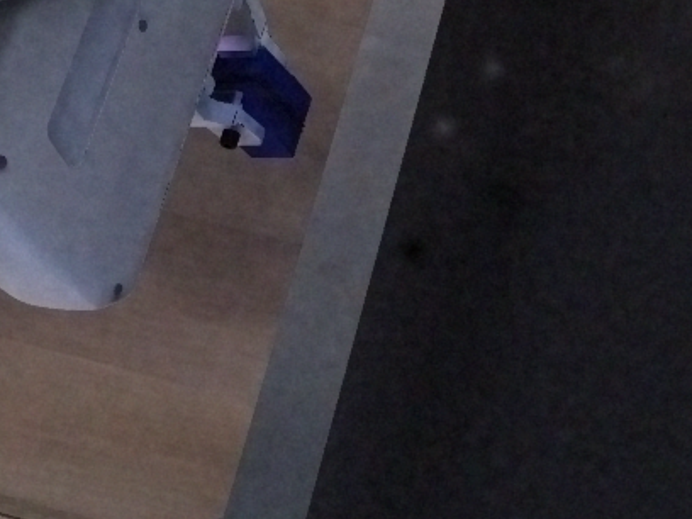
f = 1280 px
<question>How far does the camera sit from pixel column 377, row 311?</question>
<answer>about 11.3 in</answer>
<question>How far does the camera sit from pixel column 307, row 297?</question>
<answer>about 11.3 in</answer>
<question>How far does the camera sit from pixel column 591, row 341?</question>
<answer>about 11.2 in</answer>
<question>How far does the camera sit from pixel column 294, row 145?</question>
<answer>about 17.5 in</answer>
